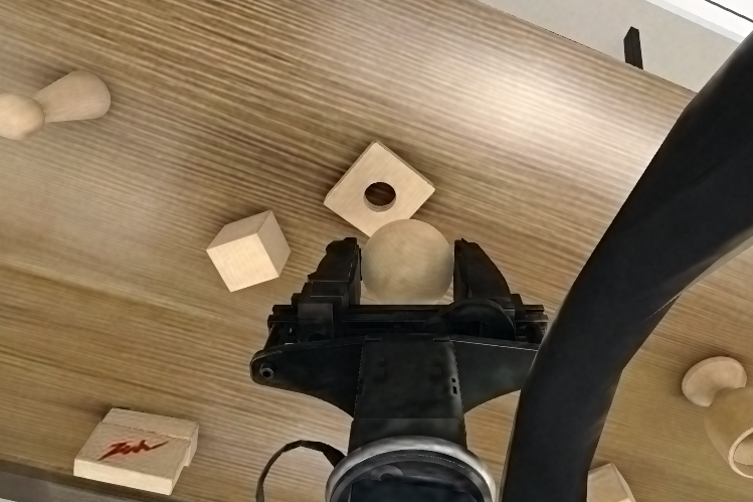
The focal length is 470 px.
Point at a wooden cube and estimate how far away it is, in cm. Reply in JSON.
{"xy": [243, 241], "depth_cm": 25.2}
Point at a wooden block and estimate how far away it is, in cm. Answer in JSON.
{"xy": [147, 458], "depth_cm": 30.8}
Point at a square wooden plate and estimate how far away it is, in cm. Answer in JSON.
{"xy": [410, 187], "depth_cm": 26.2}
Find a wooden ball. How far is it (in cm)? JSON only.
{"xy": [408, 247], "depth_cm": 19.6}
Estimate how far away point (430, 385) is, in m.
0.132
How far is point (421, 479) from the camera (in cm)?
10.7
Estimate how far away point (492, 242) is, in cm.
28.6
